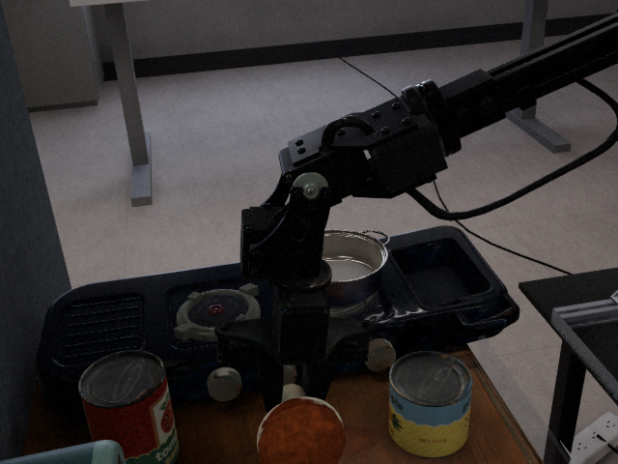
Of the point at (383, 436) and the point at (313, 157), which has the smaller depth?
point at (313, 157)
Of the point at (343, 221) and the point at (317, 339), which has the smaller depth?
point at (317, 339)
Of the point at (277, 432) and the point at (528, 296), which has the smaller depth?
point at (277, 432)
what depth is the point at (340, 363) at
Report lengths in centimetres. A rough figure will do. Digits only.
65
